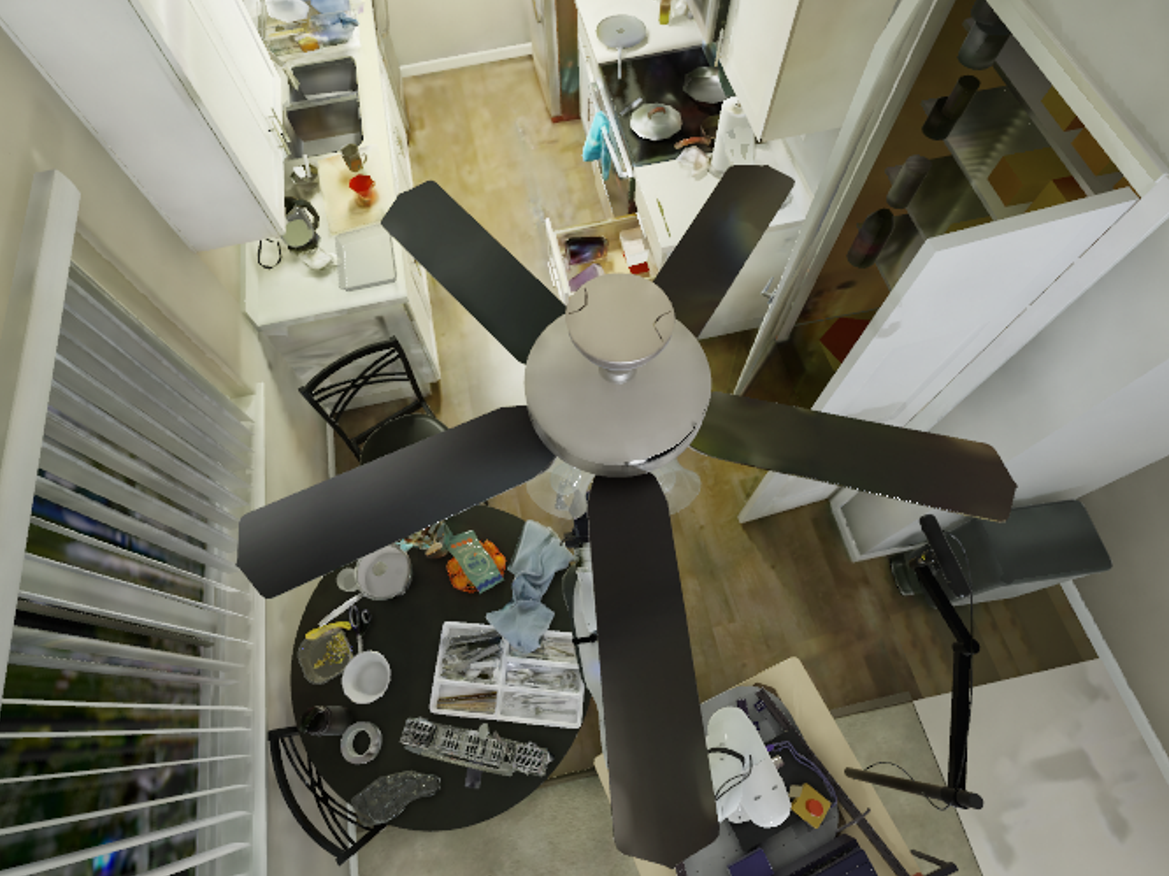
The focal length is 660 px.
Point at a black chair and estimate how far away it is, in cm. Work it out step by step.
Location: (406, 430)
Edge pixels: (331, 428), (415, 380)
Apparent size = sqrt((415 - 331)^2 + (428 - 380)^2) = 97 px
Actual size ≈ 41.1 cm
Distance from the camera = focal length * actual size / apparent size = 660 * 41.1 / 97 = 279.6 cm
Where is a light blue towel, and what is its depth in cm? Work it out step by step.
Location: (516, 629)
Edge pixels: (508, 642), (554, 533)
Apparent size = sqrt((554 - 508)^2 + (642 - 533)^2) = 118 px
Actual size ≈ 42.8 cm
Distance from the camera = focal length * actual size / apparent size = 660 * 42.8 / 118 = 239.4 cm
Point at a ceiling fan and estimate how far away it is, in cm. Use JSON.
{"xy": [615, 339], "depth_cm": 86.8}
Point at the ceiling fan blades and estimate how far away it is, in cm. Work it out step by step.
Location: (632, 545)
Edge pixels: (600, 675), (693, 667)
Apparent size = sqrt((693 - 600)^2 + (675 - 667)^2) = 93 px
Actual size ≈ 13.7 cm
Distance from the camera = focal length * actual size / apparent size = 660 * 13.7 / 93 = 97.2 cm
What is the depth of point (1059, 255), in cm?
152.4
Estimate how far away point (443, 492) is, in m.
1.074
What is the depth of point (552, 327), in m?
1.079
